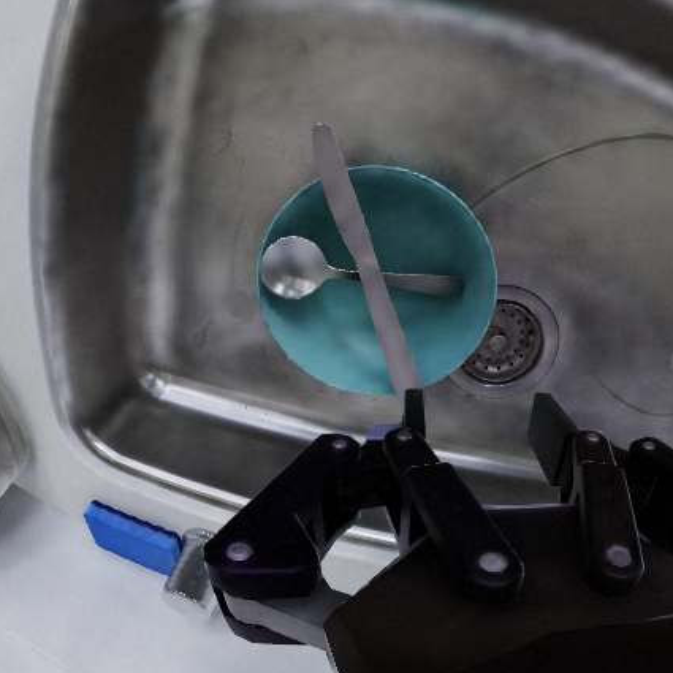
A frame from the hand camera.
<question>What's the spacing between the jaw tips and the blue sponge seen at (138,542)? I need it in cm. Leave out the unit.</question>
<answer>32.3</answer>
<question>State the distance between the gripper fingertips and the utensil seen at (399,366). I need it in cm. Leave out the unit.</question>
<answer>14.1</answer>
<question>Point (45,209) sits on which side of the fingers, left or right?</question>
<answer>left</answer>
